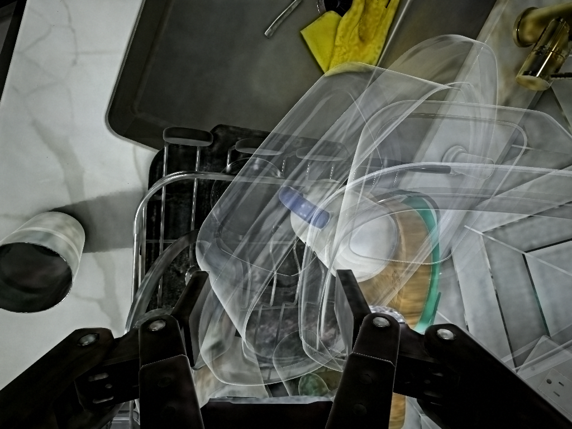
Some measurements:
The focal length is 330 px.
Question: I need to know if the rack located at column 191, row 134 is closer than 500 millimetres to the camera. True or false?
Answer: true

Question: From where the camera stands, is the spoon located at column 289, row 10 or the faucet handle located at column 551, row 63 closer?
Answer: the faucet handle

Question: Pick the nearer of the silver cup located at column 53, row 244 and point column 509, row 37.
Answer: the silver cup located at column 53, row 244

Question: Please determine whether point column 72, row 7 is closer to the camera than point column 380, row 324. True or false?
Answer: false

